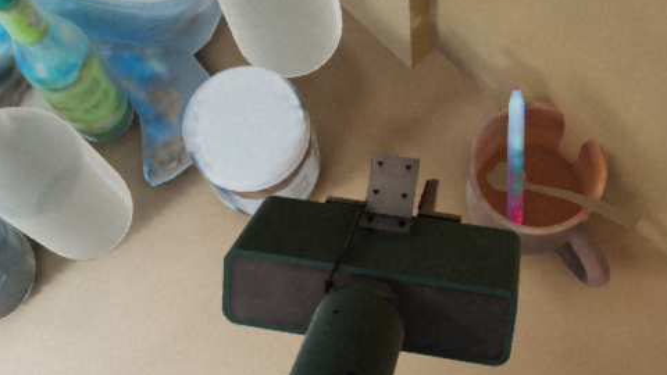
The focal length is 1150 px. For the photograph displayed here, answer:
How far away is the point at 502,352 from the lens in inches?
23.46

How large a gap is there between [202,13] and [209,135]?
12.0 centimetres

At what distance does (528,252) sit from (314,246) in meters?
0.243

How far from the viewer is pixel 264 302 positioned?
2.010 feet

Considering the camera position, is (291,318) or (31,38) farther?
(31,38)

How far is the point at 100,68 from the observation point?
79.3cm

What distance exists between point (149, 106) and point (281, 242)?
10.88 inches

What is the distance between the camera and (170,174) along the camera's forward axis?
85.4 cm

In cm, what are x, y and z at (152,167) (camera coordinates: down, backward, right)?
(-1.5, -84.8, -13.3)

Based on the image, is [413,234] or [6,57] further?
[6,57]

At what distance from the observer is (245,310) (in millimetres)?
617

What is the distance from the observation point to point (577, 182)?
83.3 cm

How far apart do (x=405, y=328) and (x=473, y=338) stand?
0.117 feet

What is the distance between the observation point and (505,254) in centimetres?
61.8

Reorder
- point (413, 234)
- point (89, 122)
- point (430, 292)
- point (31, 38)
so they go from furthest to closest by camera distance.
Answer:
point (89, 122) > point (31, 38) > point (413, 234) > point (430, 292)

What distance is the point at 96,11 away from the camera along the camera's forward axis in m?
0.798

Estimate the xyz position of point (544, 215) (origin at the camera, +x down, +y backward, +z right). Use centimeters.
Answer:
(2.1, -83.0, 15.2)

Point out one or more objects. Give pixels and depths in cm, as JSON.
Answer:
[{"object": "frosted bottle", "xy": [20, 178], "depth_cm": 69.5}, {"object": "pen", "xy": [514, 179], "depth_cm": 79.3}, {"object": "glass bottle", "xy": [293, 0], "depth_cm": 75.3}]
